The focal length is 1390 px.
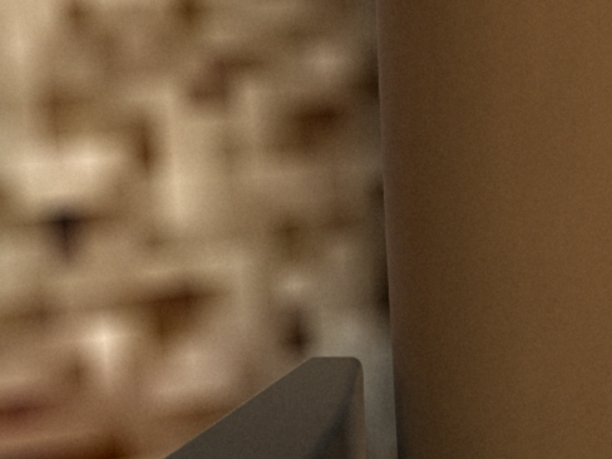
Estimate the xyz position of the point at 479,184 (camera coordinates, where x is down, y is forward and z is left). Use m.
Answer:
(-0.003, 0.092, -0.012)

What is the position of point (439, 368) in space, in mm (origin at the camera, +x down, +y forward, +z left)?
(10, 96, -9)

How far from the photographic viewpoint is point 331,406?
0.093 meters

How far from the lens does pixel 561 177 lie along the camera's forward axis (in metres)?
0.089

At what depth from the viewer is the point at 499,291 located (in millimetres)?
92

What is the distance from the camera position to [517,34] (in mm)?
89

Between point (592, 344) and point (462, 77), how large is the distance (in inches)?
0.77

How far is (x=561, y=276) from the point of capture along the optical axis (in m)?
0.089

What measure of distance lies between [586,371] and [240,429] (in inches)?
0.89

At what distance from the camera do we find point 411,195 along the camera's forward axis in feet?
0.320

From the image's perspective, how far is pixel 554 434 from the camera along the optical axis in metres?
0.091

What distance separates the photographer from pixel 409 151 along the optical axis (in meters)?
0.097

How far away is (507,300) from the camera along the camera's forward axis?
0.300 ft

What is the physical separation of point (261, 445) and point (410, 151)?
24mm

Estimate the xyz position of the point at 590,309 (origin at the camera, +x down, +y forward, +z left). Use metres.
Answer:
(0.005, 0.089, -0.018)
